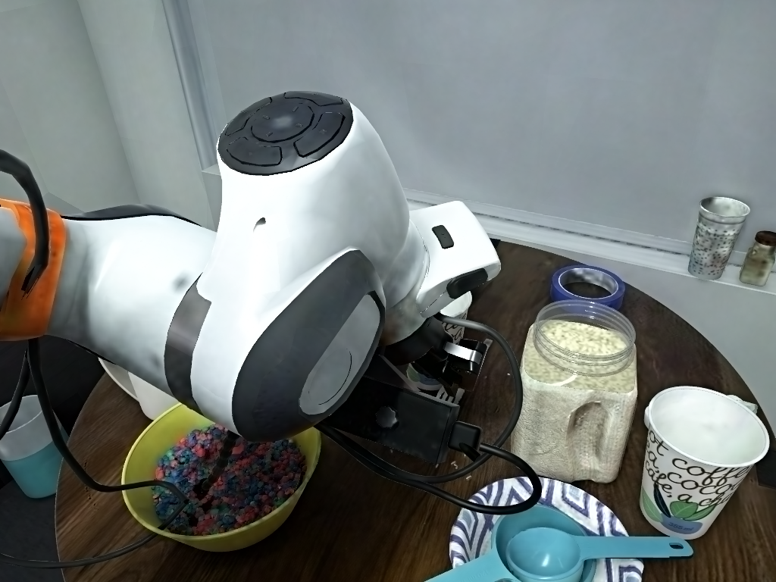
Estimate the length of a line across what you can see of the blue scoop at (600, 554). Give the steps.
Real size ≈ 14.2 cm
Edge pixels: (505, 554), (693, 554)
Size in pixels = 693 - 505 = 188 px
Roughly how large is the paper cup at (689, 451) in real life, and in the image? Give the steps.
Real size ≈ 13.0 cm
Edge pixels: (642, 512), (731, 397)
Size in pixels = √((731 - 642)² + (512 - 397)²) = 145 px
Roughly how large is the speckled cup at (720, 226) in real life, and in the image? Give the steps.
Real size ≈ 17.0 cm
Edge pixels: (711, 280), (726, 197)
Size in pixels = √((726 - 711)² + (280 - 197)²) = 84 px
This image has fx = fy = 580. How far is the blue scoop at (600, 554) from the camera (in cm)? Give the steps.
Distance = focal length × real size / size in pixels = 580 × 14.2 / 188 = 43.8 cm
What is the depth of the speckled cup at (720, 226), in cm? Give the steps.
Distance = focal length × real size / size in pixels = 580 × 17.0 / 84 = 117.4 cm
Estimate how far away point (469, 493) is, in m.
0.553
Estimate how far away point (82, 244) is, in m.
0.296
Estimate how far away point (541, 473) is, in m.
0.559
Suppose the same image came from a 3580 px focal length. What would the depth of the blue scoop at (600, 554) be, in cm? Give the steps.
Distance = focal length × real size / size in pixels = 3580 × 14.2 / 188 = 270.4 cm
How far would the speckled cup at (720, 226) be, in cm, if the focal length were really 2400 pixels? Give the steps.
Distance = focal length × real size / size in pixels = 2400 × 17.0 / 84 = 485.7 cm
